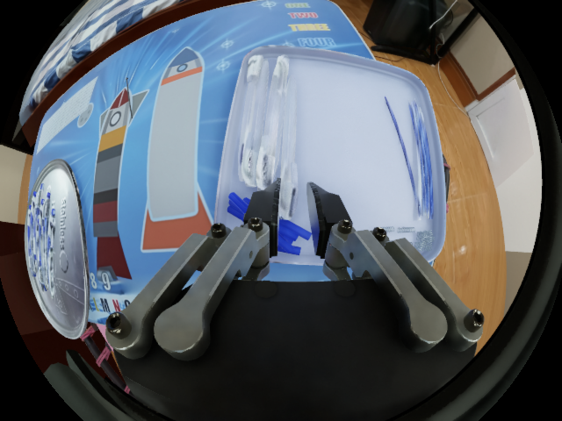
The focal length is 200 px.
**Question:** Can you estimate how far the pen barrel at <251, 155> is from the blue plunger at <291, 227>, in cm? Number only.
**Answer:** 5.9

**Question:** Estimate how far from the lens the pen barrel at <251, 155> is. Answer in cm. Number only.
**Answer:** 13.8

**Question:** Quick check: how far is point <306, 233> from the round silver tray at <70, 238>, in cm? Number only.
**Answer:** 27.5

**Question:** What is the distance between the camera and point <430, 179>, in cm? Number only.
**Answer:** 14.3

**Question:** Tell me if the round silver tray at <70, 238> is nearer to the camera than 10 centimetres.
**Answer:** no

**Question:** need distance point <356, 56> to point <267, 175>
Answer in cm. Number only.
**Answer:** 15.0

